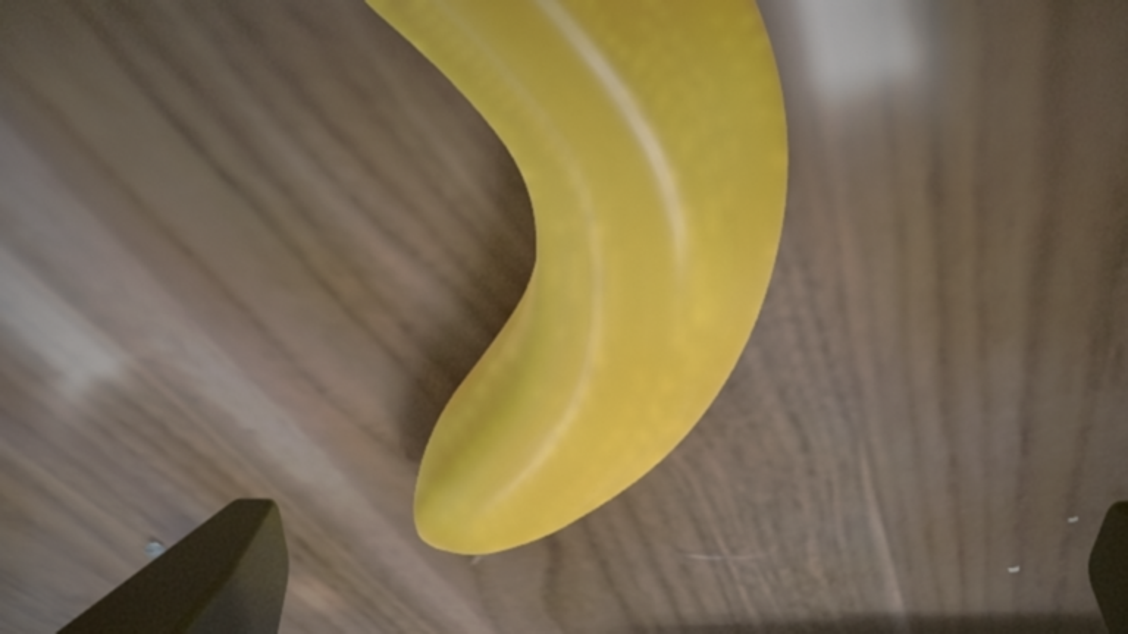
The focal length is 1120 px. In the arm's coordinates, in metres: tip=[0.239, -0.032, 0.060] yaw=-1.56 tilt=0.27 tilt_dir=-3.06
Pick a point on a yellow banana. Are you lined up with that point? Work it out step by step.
Yellow banana: pixel (635, 270)
Spot straight below the gripper: (662, 255)
Error right in the image ≈ -0.003 m
Error up in the image ≈ -0.003 m
Image right, in the arm's axes = (cos(yaw), sin(yaw)) = (cos(-1.56), sin(-1.56)) = (0.011, -1.000)
Image up, in the arm's axes = (-sin(yaw), cos(yaw)) = (1.000, 0.011)
Move = error right × image right + error up × image up = -0.003 × (0.011, -1.000) + (-0.003) × (1.000, 0.011) = (-0.003, 0.003) m
Target = tip + move = (0.239, -0.032) + (-0.003, 0.003) = (0.236, -0.029) m
Length of the move = √((-0.003)² + 0.003²) = 0.004 m
Lined up (within 0.02 m)? 0.004 < 0.02, so yes
